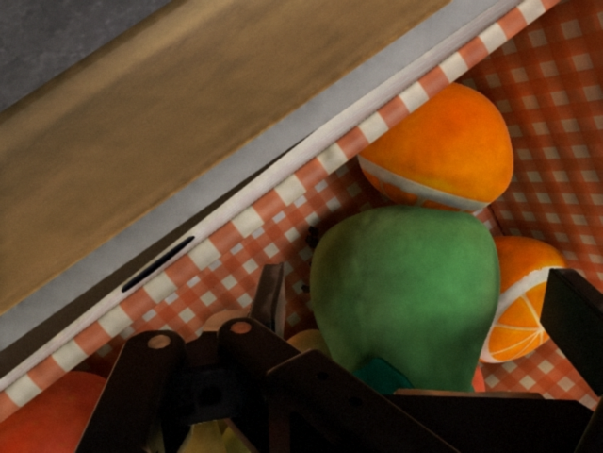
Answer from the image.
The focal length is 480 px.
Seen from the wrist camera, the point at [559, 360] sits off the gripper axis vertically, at 5 centimeters down.
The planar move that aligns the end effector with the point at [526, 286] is 5 centimeters right and 1 centimeter down.
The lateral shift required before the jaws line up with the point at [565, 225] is 7 centimeters right.
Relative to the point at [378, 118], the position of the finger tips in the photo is lower.
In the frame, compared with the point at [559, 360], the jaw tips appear higher.
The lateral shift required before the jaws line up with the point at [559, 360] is 8 centimeters right.
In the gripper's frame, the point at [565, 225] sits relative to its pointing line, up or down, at 1 centimeter up.
